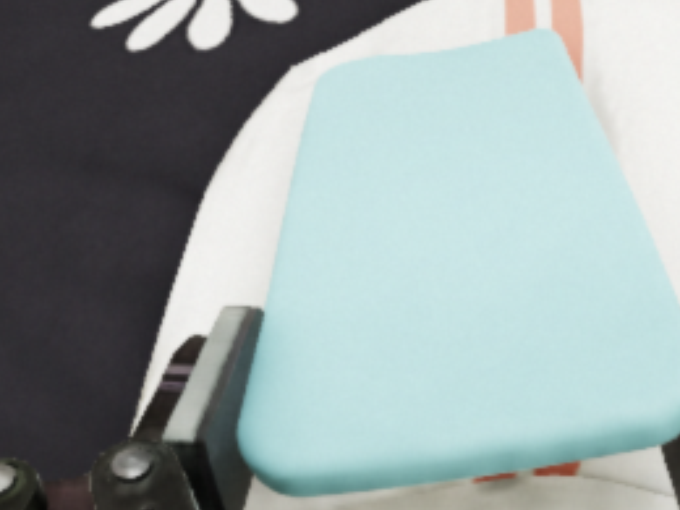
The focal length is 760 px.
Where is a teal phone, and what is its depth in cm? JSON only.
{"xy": [398, 320], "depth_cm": 12.1}
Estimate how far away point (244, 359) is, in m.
0.115
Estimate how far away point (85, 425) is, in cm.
17.0
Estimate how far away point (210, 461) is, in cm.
9.7
